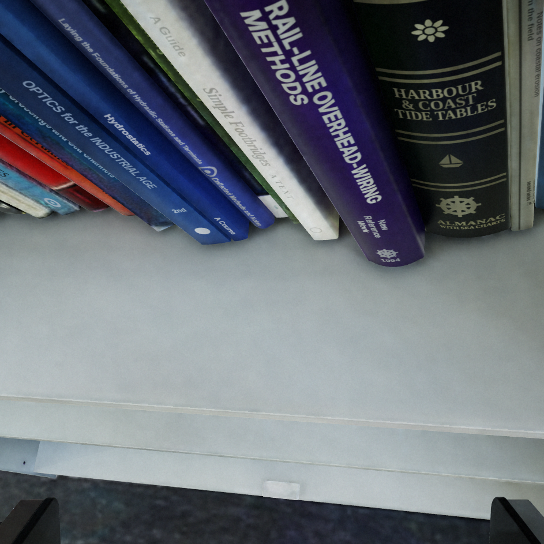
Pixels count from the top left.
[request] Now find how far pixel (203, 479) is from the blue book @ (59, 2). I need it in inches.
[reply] 38.5 in
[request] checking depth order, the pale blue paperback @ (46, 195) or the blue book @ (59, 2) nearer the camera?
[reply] the blue book
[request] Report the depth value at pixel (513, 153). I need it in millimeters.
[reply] 330 mm
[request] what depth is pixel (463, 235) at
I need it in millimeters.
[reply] 410 mm
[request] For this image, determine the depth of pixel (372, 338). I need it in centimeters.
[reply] 40.8 cm
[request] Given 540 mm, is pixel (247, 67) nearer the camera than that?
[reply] yes
